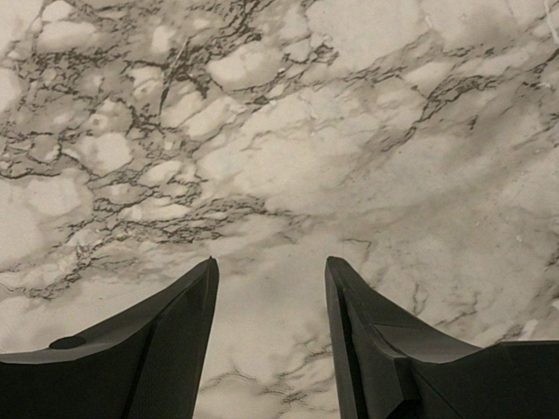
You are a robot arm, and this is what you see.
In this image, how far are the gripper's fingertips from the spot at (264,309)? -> 9 centimetres
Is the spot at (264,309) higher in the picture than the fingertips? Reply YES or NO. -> NO
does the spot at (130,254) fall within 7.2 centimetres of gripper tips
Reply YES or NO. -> NO
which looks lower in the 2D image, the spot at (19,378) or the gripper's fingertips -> the spot at (19,378)
